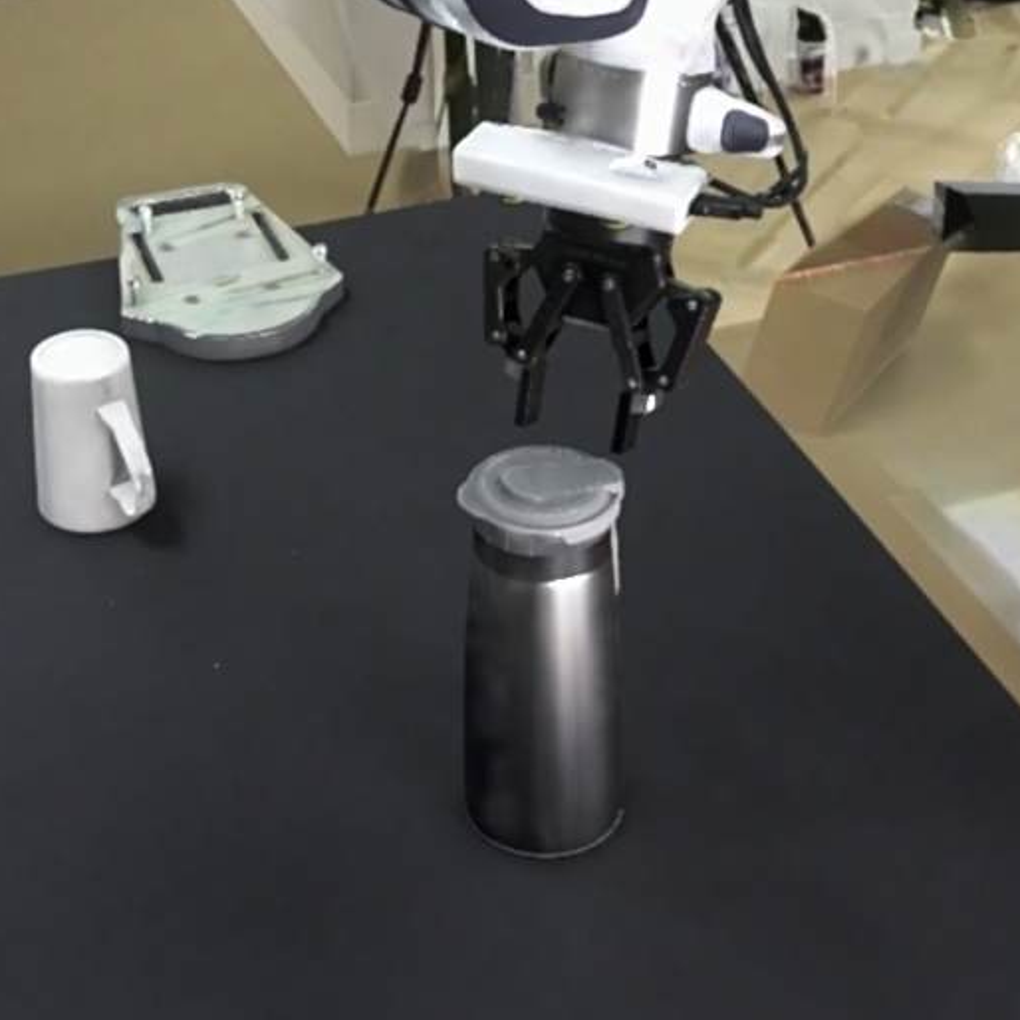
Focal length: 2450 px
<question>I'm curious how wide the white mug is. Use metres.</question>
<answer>0.08 metres</answer>
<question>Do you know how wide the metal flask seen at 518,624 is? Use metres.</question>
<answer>0.09 metres</answer>
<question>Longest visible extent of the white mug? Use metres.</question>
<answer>0.14 metres</answer>
